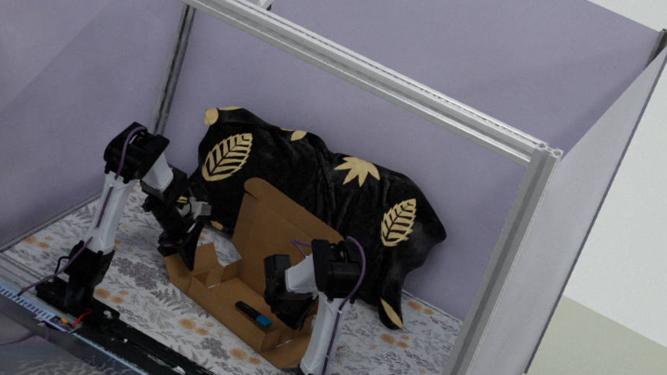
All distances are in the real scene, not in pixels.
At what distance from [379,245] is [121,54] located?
828 millimetres

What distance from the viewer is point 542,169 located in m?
2.117

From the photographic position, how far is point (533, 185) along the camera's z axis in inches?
83.97

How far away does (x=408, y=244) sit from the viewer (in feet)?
11.003

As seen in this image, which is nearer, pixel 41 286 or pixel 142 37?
pixel 41 286

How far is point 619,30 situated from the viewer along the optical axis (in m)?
3.096

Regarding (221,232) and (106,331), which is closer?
(106,331)

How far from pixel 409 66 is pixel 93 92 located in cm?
81.2

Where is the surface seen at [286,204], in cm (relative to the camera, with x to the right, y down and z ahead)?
(-11.4, 4.1, 318.3)

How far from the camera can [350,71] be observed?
7.256ft

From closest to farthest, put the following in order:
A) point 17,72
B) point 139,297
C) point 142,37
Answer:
1. point 17,72
2. point 139,297
3. point 142,37

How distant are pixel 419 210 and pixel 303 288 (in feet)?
1.813

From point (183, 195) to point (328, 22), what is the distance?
2.036ft

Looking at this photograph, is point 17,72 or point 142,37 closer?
point 17,72

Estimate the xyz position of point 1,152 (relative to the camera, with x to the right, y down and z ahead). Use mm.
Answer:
(-776, -82, 3067)

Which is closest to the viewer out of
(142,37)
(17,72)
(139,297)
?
(17,72)

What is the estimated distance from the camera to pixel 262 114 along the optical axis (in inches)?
141.77

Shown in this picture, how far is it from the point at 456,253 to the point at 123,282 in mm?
886

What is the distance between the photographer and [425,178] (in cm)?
344.8

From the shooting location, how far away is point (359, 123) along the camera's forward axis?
11.420 ft

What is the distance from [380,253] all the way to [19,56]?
1024 mm

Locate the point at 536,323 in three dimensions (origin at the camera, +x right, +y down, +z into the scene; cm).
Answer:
(50.0, 33.4, 319.9)

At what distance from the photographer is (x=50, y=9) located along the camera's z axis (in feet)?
9.749
